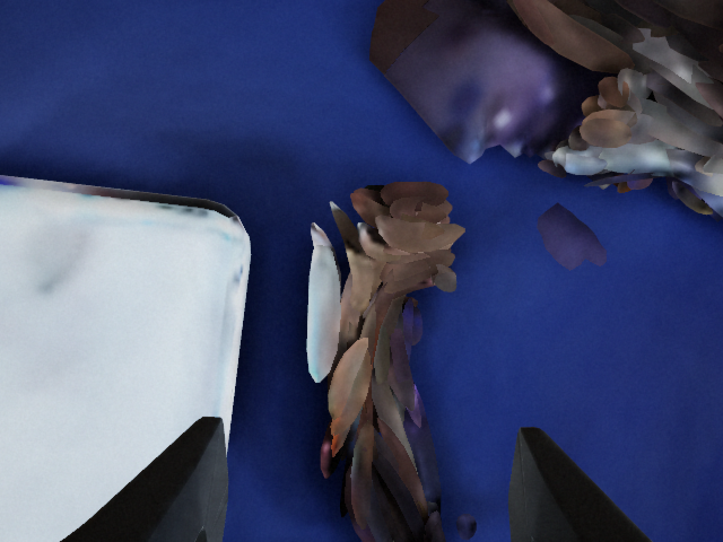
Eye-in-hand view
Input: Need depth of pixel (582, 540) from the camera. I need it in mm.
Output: roughly 81 mm
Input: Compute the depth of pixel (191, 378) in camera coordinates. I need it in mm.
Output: roughly 159 mm
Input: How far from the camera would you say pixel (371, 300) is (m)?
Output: roughly 0.179 m
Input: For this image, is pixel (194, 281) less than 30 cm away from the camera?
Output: yes
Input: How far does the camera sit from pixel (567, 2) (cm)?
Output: roughly 18.3 cm
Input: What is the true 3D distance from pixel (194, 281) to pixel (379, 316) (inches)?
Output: roughly 1.5 in
